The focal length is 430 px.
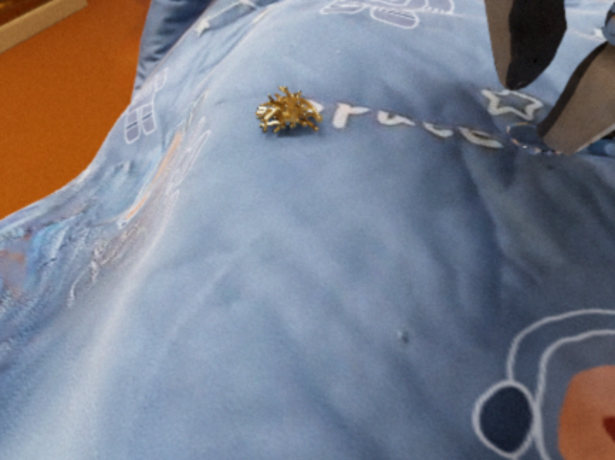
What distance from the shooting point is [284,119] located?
134 mm

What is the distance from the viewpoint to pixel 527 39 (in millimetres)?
135

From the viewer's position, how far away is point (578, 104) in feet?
0.333

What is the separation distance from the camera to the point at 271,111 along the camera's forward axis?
0.446 feet

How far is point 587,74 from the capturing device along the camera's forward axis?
98mm

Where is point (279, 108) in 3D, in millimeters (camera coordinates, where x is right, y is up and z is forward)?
(-9, 39, 136)

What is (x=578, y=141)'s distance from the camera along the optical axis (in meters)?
0.107

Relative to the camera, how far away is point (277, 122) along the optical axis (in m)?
0.135

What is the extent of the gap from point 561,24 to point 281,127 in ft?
0.310

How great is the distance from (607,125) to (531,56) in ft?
0.173

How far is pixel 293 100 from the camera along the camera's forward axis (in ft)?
0.457

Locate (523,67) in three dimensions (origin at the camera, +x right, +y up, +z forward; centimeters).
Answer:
(7.1, 5.4, 14.2)
